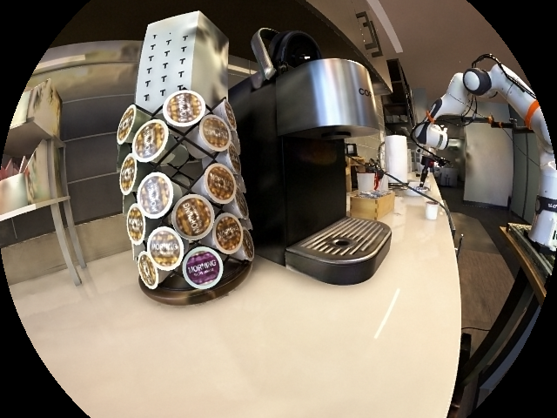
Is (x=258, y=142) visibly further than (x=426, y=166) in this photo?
No

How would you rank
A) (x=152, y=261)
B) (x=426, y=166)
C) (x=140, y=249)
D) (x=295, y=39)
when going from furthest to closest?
(x=426, y=166), (x=295, y=39), (x=140, y=249), (x=152, y=261)

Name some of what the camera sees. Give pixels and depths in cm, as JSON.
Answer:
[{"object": "coffee pod", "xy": [216, 131], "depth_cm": 20.9}, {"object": "drip tray", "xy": [338, 239], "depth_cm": 30.2}]

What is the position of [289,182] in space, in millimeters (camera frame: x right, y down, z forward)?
(16, -38, 277)

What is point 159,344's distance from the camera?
0.141 meters

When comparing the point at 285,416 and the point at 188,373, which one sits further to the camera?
the point at 188,373

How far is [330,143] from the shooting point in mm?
347

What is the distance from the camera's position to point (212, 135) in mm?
204

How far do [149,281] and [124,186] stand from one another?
125 millimetres

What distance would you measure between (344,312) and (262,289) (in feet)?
0.373

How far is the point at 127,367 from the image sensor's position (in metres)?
0.099

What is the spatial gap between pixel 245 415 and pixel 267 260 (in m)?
0.259

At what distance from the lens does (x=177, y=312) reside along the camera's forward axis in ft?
0.646

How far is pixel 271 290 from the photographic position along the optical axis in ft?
0.808

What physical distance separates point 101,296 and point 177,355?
199 mm

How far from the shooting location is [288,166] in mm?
272

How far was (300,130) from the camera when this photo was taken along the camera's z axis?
0.227m

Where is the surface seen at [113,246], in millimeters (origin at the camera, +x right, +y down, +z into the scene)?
(-410, 92, 352)
